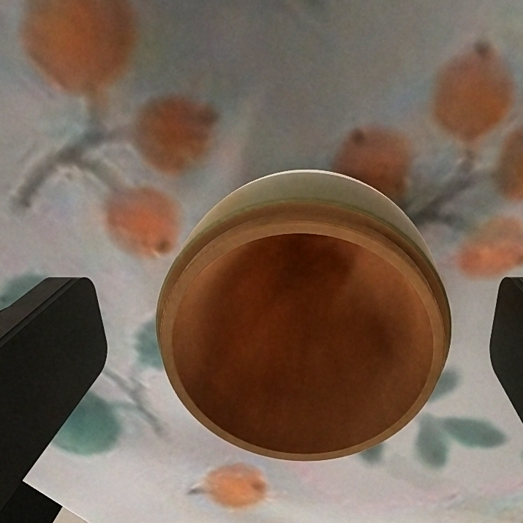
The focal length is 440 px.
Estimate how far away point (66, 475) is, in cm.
16.7
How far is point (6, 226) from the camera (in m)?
0.130
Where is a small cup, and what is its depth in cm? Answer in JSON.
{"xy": [331, 295], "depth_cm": 12.2}
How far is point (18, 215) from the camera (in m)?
0.129
